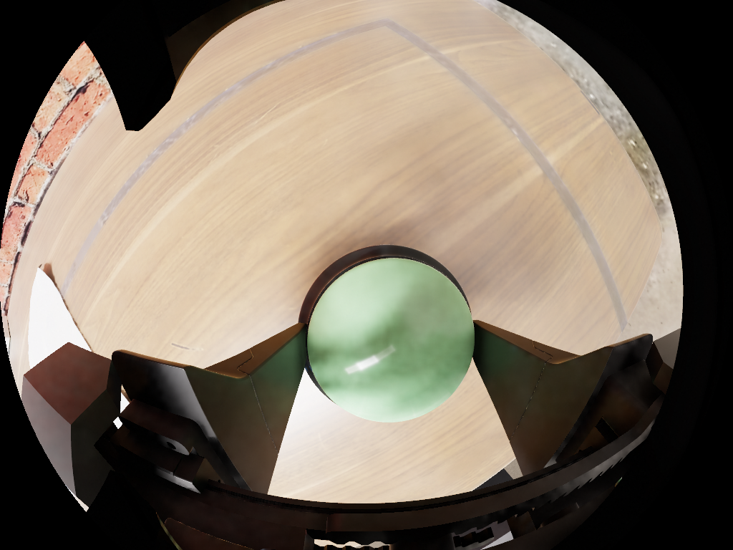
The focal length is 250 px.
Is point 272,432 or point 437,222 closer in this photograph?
point 272,432

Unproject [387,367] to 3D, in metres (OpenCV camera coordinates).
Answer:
(0.008, 0.033, 0.086)

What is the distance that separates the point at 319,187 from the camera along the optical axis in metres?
0.186

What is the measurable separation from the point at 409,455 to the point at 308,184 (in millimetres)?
236

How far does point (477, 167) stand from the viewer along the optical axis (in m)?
0.192

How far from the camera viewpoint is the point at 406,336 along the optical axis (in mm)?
87

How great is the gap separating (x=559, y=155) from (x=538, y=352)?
25.7 centimetres

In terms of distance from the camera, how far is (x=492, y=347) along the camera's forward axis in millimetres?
87

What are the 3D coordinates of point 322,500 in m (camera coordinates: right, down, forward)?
(-0.041, 0.208, 0.166)

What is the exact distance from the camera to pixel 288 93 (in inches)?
7.62

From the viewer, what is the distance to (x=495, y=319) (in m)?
0.183

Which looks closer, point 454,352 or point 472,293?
point 454,352

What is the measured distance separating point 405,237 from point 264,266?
0.108m

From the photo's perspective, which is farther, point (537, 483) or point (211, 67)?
point (211, 67)

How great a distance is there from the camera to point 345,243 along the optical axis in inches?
7.24

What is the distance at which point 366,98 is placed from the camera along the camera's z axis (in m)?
0.195

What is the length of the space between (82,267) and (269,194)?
28.8 cm
